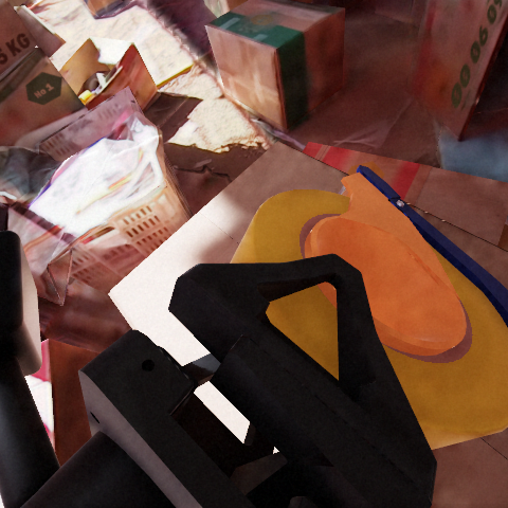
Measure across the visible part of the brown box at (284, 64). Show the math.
True span ~ 46.9 cm
Opposite edges: (217, 64), (342, 64)
Span in the image = 342 - 217 = 125 px
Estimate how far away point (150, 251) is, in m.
0.786
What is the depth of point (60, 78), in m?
0.891
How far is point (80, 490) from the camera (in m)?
0.066
